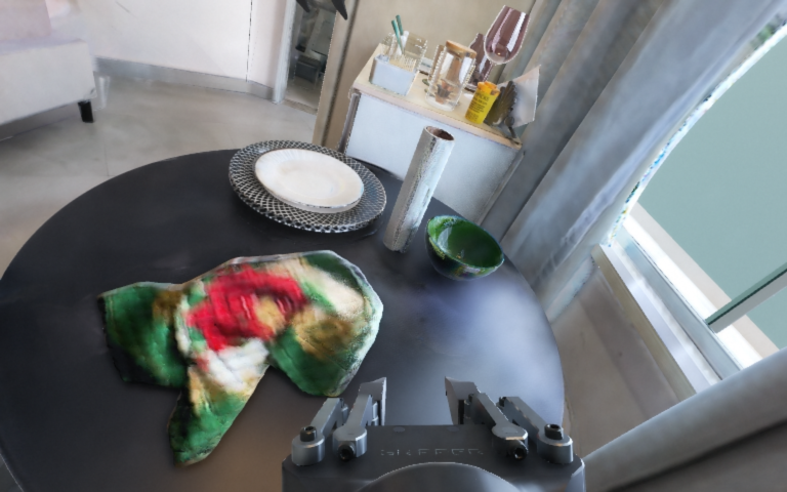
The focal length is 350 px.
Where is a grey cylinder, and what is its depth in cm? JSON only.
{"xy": [430, 172], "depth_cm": 49.5}
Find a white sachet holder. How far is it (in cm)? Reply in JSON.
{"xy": [390, 82], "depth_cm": 70.2}
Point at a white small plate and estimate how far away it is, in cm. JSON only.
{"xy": [314, 190], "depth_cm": 61.0}
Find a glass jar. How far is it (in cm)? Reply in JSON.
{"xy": [446, 80], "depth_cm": 69.9}
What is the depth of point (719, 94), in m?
0.459
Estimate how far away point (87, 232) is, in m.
0.419
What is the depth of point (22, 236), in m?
1.232
